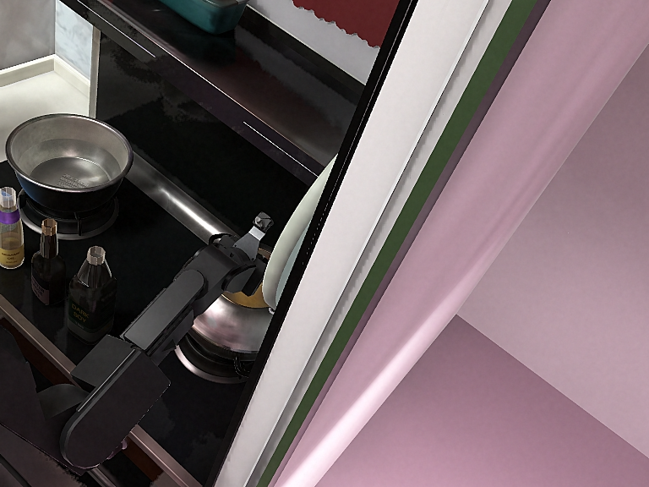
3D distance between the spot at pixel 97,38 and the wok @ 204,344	0.80 m
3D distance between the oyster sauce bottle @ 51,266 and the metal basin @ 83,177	0.27 m
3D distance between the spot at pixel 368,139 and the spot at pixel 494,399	2.15 m
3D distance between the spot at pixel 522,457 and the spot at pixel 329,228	2.02 m
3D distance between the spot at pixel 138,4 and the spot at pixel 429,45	0.94 m
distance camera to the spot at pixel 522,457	2.39 m
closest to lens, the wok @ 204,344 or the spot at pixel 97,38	The wok @ 204,344
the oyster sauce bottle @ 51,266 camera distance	1.26 m
